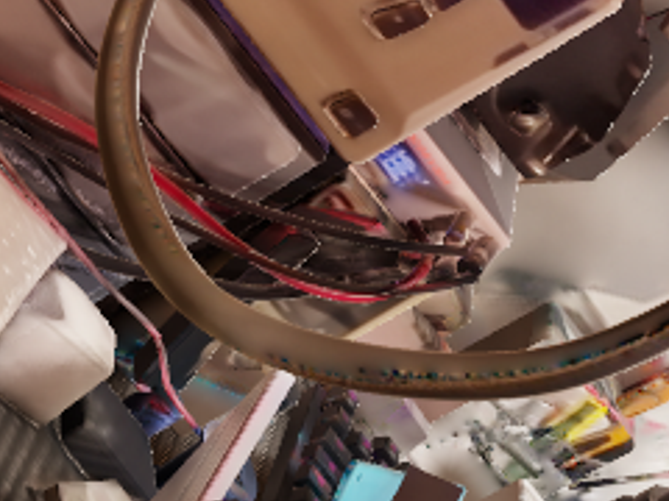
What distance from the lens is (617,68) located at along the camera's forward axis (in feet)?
3.749

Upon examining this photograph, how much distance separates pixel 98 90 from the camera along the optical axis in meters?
0.919

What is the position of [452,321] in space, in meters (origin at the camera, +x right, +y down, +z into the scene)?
(0.066, 0.040, 1.357)

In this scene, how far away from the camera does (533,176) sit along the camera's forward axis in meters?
1.154

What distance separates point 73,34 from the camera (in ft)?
3.493

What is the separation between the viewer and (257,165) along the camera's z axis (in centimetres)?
108.2

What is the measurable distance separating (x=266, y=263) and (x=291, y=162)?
54 mm

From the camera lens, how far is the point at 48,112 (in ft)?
3.477

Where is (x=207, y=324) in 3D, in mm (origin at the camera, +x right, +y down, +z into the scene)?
(-45, 26, 853)

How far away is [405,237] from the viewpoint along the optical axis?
112.7 cm

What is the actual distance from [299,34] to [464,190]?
125 mm

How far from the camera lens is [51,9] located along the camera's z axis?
3.473 ft

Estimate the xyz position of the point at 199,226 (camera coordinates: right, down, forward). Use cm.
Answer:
(-5.9, -1.0, 106.1)

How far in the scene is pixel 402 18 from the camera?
1.036 metres
